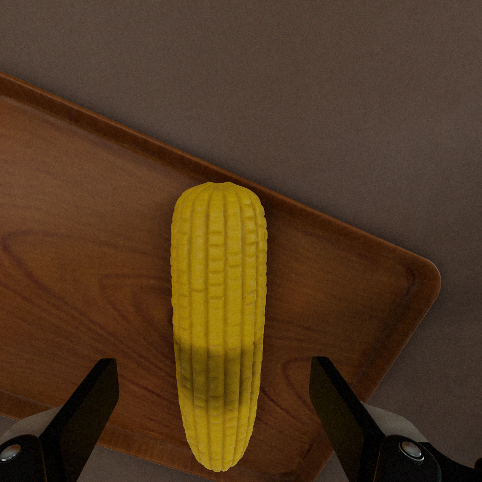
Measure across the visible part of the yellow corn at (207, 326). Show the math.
Physical size: about 4.8 cm
Opposite edges: (173, 326), (263, 327)
Size in pixels = sqrt((263 - 173)^2 + (327 - 326)^2) = 90 px
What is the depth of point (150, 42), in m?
0.132
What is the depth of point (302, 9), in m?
0.128
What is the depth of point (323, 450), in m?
0.185
